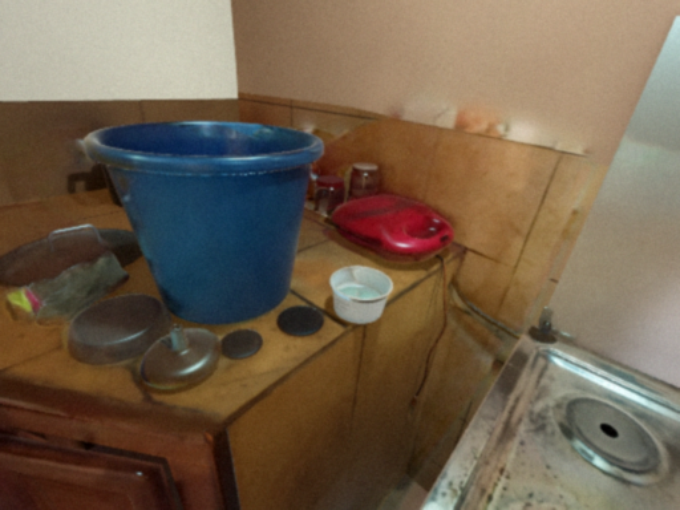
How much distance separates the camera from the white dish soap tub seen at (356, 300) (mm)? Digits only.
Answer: 515
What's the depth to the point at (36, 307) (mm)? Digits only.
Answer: 509
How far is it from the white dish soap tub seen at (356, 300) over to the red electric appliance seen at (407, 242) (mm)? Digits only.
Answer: 222
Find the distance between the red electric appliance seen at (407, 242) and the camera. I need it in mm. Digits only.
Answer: 681
